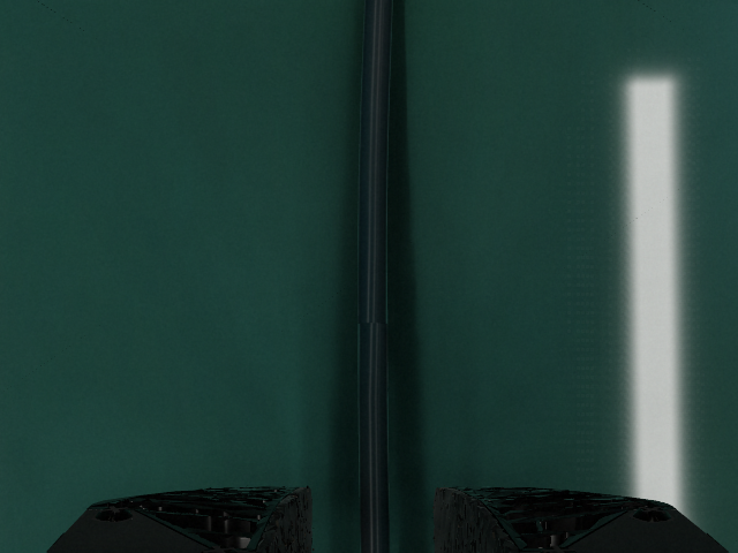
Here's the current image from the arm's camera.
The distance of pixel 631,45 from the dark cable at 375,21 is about two inches.
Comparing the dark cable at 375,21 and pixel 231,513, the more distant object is the dark cable at 375,21.
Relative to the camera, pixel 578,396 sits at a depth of eight inches.
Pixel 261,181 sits eight inches from the camera.
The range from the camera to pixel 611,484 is eight inches.
